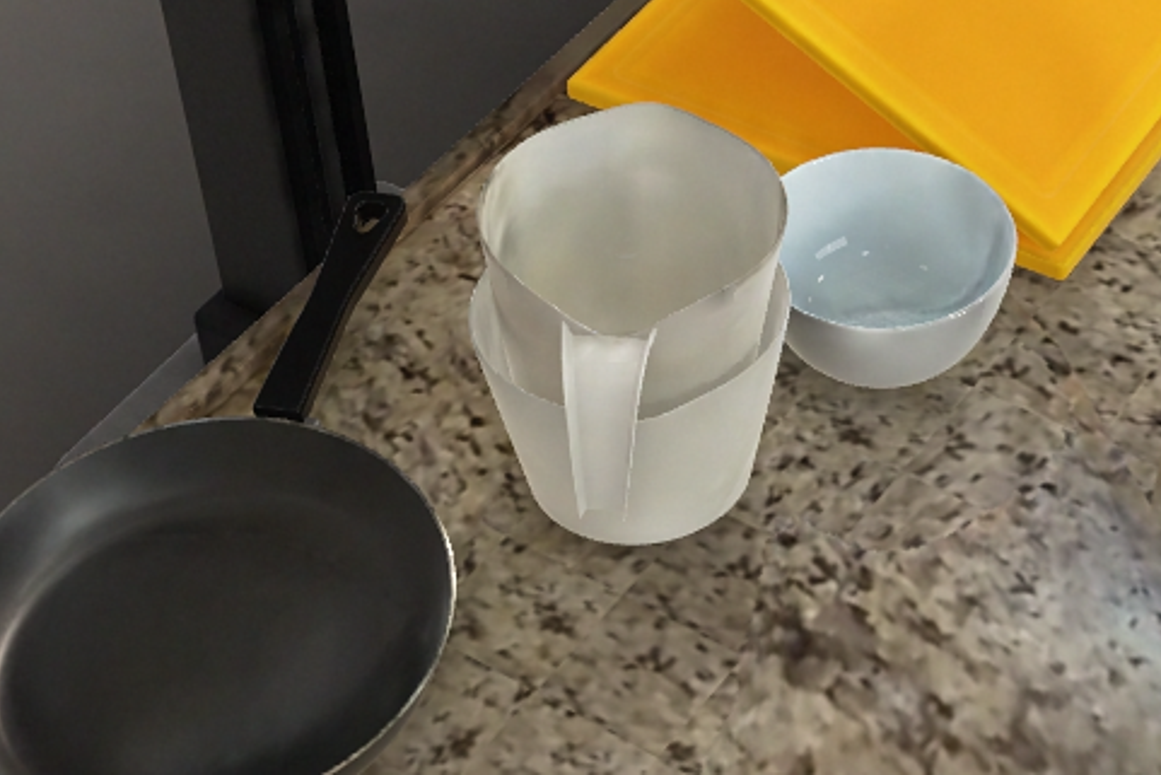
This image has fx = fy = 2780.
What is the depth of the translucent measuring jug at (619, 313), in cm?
121.7
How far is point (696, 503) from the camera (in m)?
1.24
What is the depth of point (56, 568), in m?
1.28
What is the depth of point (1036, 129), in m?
1.38
